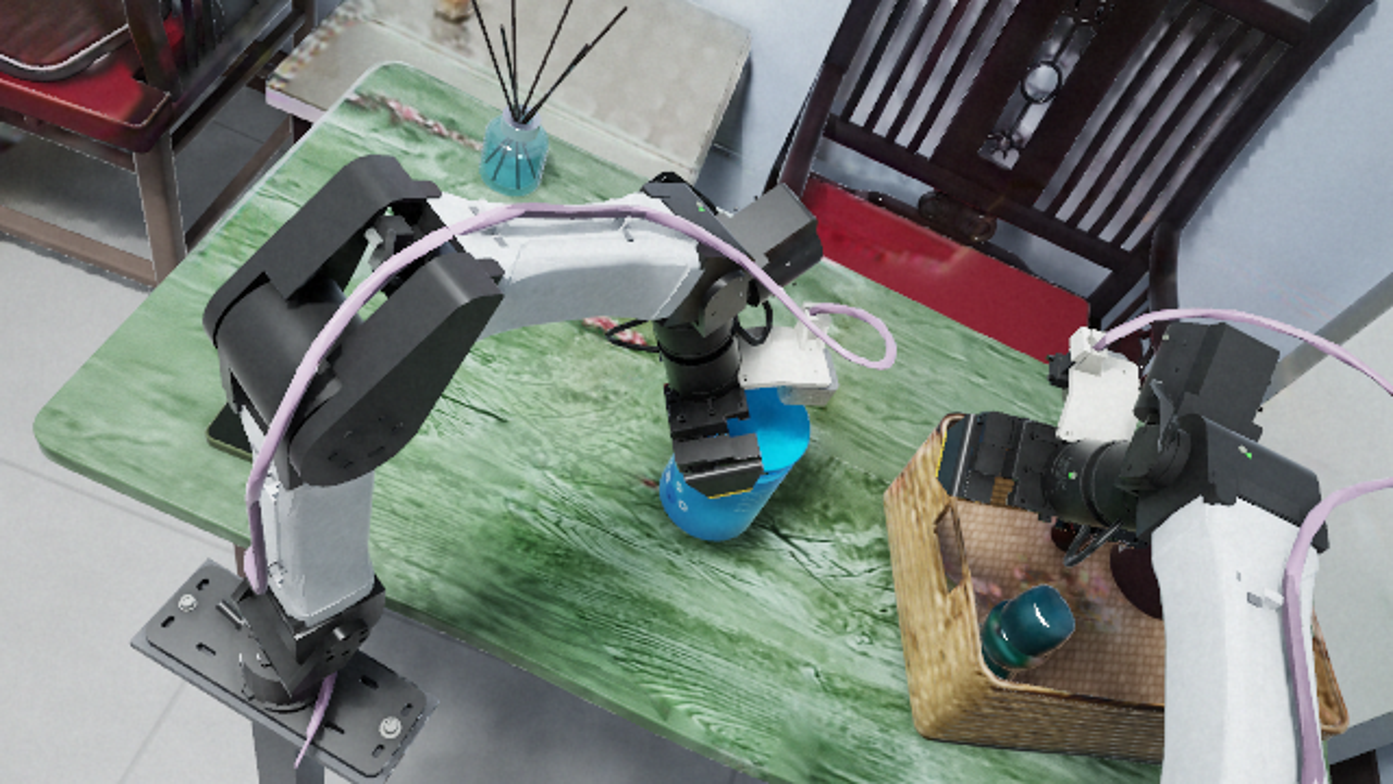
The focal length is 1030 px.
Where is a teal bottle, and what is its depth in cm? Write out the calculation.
Pixel: (499, 164)
Edges: (481, 150), (543, 164)
Size in pixels = √((543 - 481)² + (164 - 150)²) = 64 px
True size ≈ 6.7 cm
Depth = focal length · true size / size in pixels = 1030 · 6.7 / 64 = 107.8 cm
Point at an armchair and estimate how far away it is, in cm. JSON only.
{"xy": [995, 192], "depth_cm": 168.8}
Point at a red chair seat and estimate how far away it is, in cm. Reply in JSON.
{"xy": [125, 109], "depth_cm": 135.3}
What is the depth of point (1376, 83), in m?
1.524
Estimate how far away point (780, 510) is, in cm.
99.2
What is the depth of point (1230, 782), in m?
0.409
